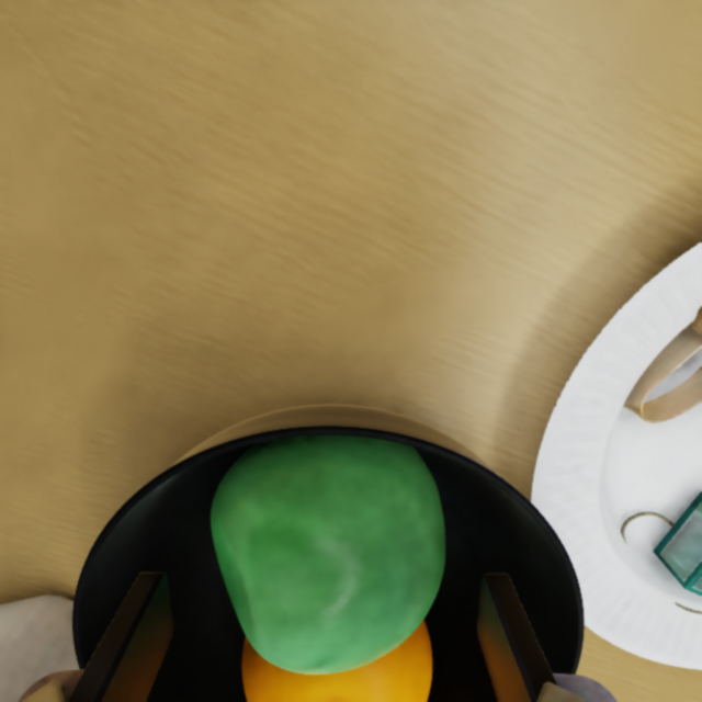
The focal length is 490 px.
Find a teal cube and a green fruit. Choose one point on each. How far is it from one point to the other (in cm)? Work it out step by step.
Teal cube: pixel (677, 547), depth ≈ 22.2 cm
Green fruit: pixel (308, 588), depth ≈ 12.5 cm
Gap across the image ≈ 16.2 cm
Depth gap = 22.2 − 12.5 = 9.7 cm
Straight-line distance = √(gap across the image² + depth gap²) = √(16.2² + 9.7²) = 18.9 cm
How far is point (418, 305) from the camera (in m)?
0.20
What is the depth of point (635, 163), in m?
0.18
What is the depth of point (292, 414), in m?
0.16
